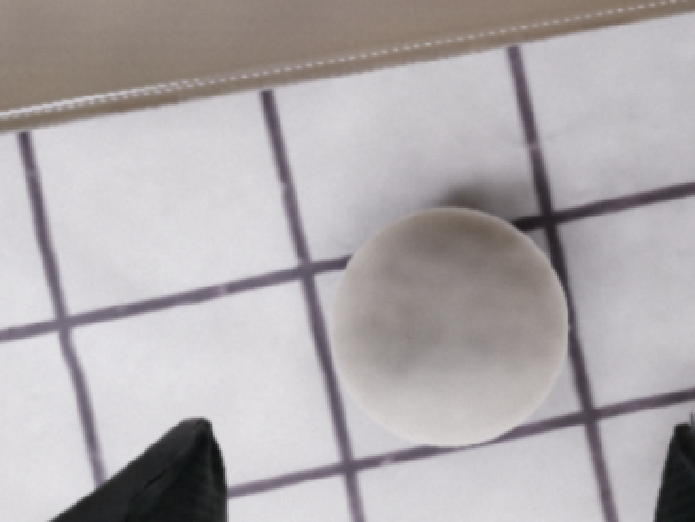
**Question:** Can you tell how far the white table tennis ball @ (x=473, y=360) is from the camera?
(A) 13.0 centimetres
(B) 6.8 centimetres
**Answer:** A

**Question:** How far away from the viewer does point (x=440, y=297) sit?
(A) 21.7 centimetres
(B) 13.1 centimetres
**Answer:** B

**Question:** What's the extra depth of point (x=80, y=420) beyond point (x=123, y=40)?
(A) 9.4 centimetres
(B) 4.5 centimetres
**Answer:** A

**Question:** Tell me how far it is between the white table tennis ball @ (x=473, y=360) and point (x=288, y=91).
(A) 7.1 centimetres
(B) 3.7 centimetres
**Answer:** A

**Question:** What is the depth value of point (x=355, y=350)?
(A) 13.8 centimetres
(B) 22.3 centimetres
**Answer:** A

**Question:** i need the depth for point (x=288, y=91)
(A) 8.6 centimetres
(B) 17.3 centimetres
**Answer:** B

**Question:** Pick the nearer of point (x=641, y=280) and point (x=70, y=91).
(A) point (x=70, y=91)
(B) point (x=641, y=280)
**Answer:** A

**Question:** how far point (x=355, y=350) from point (x=641, y=280)
(A) 3.1 centimetres
(B) 12.7 centimetres
(C) 6.2 centimetres
**Answer:** C

